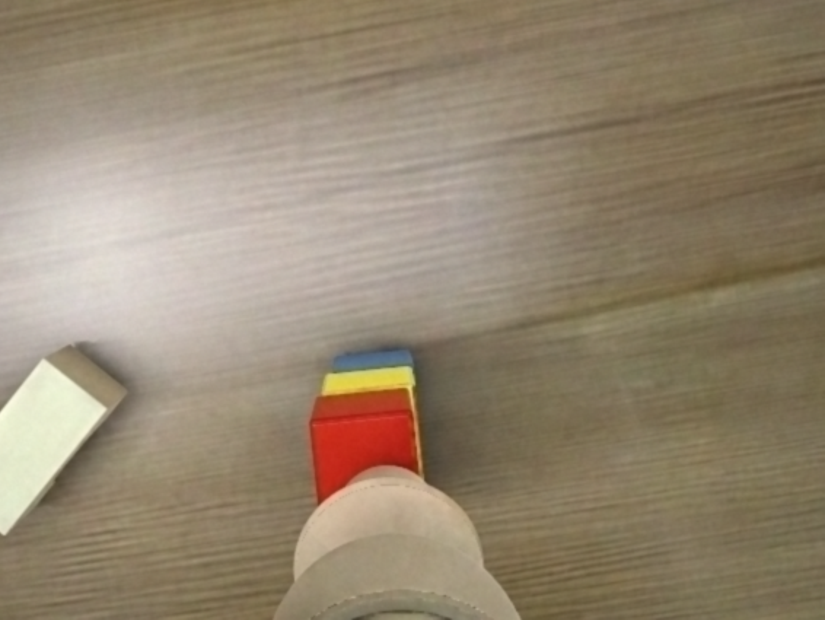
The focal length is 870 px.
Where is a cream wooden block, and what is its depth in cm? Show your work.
Location: (56, 422)
Edge pixels: (0, 411), (66, 463)
Apparent size = sqrt((66 - 0)**2 + (463 - 411)**2) = 84 px
Actual size ~ 3.0 cm
Depth = focal length * actual size / apparent size = 870 * 3.0 / 84 = 31.1 cm
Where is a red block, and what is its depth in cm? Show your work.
Location: (379, 439)
Edge pixels: (312, 451), (416, 440)
Apparent size = sqrt((416 - 312)**2 + (451 - 440)**2) = 105 px
Actual size ~ 3.0 cm
Depth = focal length * actual size / apparent size = 870 * 3.0 / 105 = 24.9 cm
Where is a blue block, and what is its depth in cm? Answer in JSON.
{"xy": [401, 359], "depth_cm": 32.0}
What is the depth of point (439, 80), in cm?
32.9
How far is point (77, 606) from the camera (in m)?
0.349
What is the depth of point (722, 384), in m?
0.339
